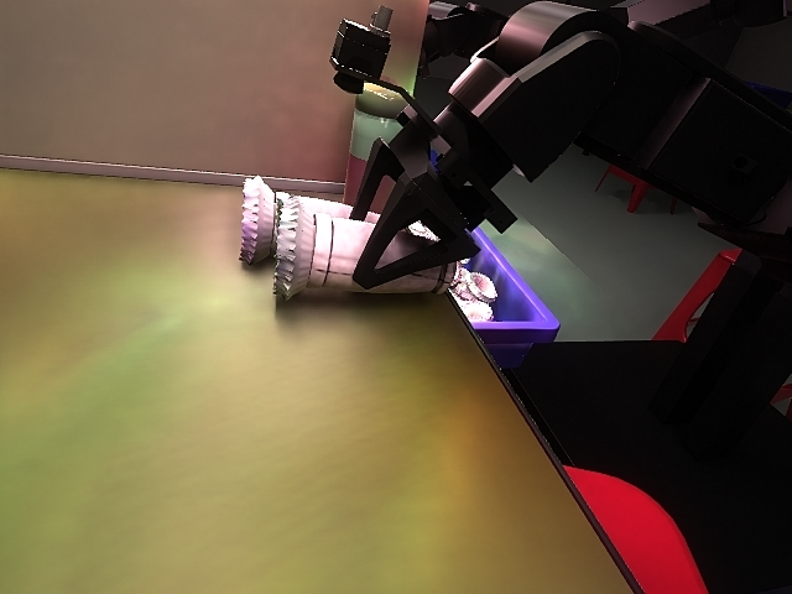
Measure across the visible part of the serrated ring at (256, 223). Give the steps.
Physical span ≈ 6.4 cm
Edges: (255, 263), (260, 178)
Span in pixels = √((260 - 255)² + (263 - 178)²) = 85 px
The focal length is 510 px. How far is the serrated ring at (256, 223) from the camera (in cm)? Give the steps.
Distance = focal length · physical span / span in pixels = 510 · 6.4 / 85 = 38.4 cm
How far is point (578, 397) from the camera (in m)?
1.070
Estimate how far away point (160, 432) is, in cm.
24.6
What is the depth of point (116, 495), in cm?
21.5
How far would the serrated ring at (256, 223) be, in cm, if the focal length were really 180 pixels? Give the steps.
Distance = focal length · physical span / span in pixels = 180 · 6.4 / 85 = 13.6 cm
